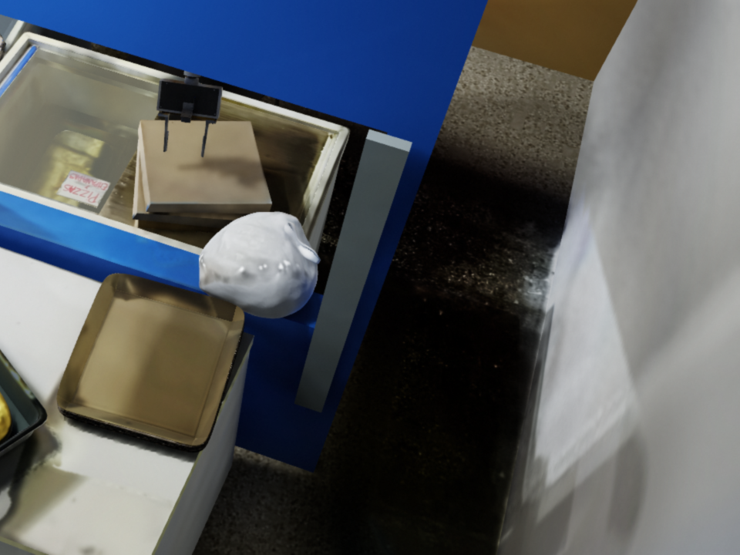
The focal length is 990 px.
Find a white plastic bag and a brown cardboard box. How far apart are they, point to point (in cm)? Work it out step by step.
White plastic bag: pixel (258, 263), depth ≈ 238.2 cm
Brown cardboard box: pixel (139, 208), depth ≈ 258.8 cm
Difference across the image ≈ 34.0 cm
Depth difference = 258.8 - 238.2 = 20.6 cm
Distance = sqrt(difference across the image^2 + depth difference^2) = sqrt(34.0^2 + 20.6^2) = 39.8 cm
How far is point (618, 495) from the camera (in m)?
2.198
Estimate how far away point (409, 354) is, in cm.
353.6
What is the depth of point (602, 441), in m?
2.449
